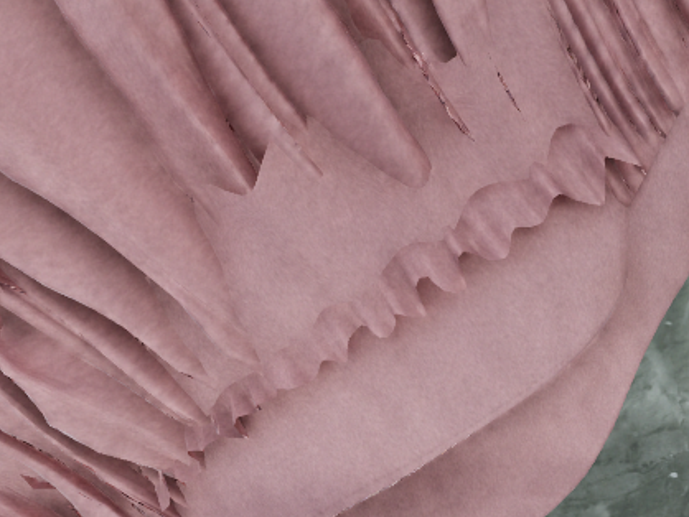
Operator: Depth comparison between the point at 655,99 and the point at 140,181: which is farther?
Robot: The point at 140,181
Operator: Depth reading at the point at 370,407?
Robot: About 16.4cm
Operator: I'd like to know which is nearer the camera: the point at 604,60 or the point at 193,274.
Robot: The point at 604,60
